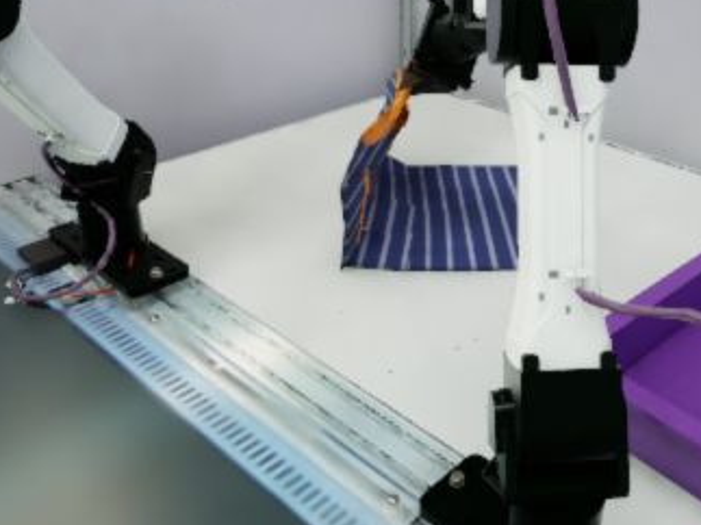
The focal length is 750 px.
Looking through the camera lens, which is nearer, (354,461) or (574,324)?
(574,324)

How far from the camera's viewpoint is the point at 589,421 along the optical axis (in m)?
0.464

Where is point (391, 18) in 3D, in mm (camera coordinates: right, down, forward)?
(86, -496, 1488)

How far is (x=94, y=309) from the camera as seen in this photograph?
0.866 m

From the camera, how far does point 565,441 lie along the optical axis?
0.468m

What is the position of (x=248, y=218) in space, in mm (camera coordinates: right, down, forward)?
(-127, -62, 1036)

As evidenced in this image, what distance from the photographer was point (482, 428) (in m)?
0.674

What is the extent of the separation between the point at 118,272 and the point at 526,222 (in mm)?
545

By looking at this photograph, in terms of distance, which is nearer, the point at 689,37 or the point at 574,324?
the point at 574,324

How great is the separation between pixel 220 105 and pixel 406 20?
16.99 inches

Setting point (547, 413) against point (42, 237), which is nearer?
point (547, 413)

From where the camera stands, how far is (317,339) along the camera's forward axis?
801mm

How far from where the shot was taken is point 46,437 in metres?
0.706

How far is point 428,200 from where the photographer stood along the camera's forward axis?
104.8 cm

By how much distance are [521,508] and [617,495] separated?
0.206 feet

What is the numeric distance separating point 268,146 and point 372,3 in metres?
0.410

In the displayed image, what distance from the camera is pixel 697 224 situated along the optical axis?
96.5 cm
